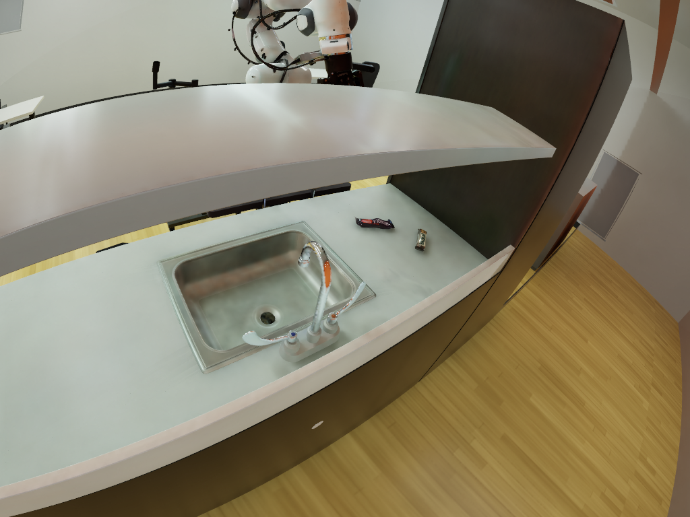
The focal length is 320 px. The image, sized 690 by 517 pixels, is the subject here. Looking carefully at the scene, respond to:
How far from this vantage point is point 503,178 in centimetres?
97.4

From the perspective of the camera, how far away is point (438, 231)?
1.169 meters

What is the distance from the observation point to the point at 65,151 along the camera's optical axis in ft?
0.554

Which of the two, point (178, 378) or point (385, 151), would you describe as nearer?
point (385, 151)

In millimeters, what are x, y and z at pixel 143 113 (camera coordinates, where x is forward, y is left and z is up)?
(234, 186, 134)

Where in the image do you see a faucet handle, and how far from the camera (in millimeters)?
[248,339], 563 millimeters

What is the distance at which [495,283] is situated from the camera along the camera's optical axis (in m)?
1.154

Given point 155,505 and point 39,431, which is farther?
point 155,505

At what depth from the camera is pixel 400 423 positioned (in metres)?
1.425

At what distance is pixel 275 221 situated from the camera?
996 millimetres

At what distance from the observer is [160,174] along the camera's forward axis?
0.175 metres

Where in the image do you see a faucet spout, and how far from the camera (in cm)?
(327, 285), 55.8 cm

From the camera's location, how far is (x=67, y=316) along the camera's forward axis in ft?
1.814

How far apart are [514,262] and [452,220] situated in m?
0.314

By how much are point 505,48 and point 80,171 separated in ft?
3.739

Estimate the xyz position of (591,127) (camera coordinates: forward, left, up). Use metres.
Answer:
(0.808, -0.850, 0.451)

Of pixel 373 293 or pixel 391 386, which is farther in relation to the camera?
pixel 391 386

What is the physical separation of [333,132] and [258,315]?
0.680 meters

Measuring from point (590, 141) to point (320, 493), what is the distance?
179.0 centimetres
